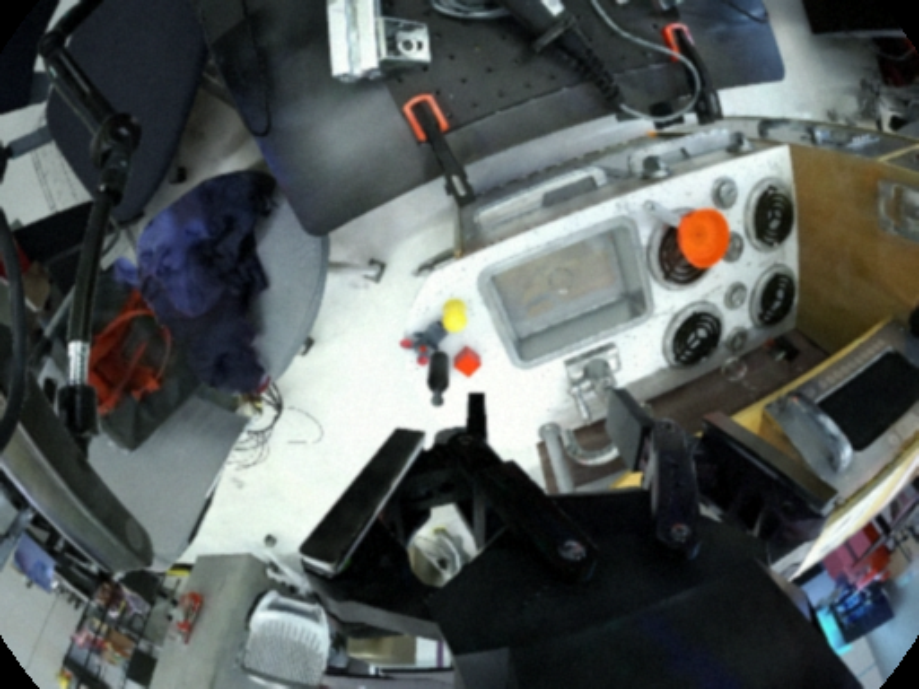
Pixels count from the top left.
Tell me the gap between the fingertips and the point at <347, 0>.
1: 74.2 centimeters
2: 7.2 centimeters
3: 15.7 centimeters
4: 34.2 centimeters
4
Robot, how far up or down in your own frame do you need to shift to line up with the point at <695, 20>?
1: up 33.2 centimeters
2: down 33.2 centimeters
1
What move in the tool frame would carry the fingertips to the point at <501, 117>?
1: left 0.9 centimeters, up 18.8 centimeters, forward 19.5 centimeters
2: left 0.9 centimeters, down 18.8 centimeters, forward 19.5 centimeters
1
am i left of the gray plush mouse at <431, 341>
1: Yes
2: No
2
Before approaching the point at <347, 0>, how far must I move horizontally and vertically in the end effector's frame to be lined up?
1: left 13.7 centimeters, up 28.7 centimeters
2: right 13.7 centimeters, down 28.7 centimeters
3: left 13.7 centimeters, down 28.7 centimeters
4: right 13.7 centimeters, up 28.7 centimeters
1
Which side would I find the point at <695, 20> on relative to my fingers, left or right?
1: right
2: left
1
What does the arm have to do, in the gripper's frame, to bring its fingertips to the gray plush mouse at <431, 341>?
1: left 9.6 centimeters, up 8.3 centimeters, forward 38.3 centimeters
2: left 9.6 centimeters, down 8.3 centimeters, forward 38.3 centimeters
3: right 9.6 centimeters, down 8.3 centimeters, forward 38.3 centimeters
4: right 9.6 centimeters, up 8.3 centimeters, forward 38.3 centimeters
2
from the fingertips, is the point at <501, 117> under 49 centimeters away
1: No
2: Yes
2
